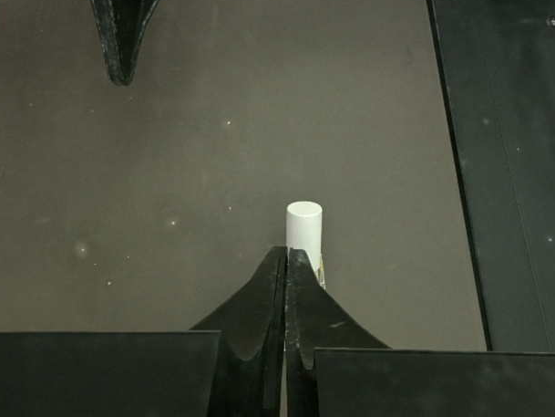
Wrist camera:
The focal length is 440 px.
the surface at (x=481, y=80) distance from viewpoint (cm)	28
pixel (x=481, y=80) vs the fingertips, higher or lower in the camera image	higher
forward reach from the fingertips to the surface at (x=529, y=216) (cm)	7
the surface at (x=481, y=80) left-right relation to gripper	right
